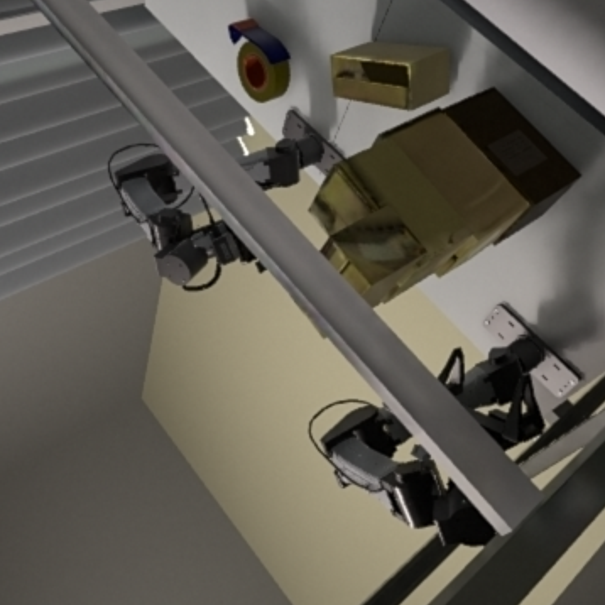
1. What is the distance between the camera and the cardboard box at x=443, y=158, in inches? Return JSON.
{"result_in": 38.3}
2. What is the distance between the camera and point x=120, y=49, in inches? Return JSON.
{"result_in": 32.2}
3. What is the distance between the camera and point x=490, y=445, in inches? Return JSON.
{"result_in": 25.1}
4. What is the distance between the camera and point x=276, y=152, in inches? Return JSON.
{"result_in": 54.2}
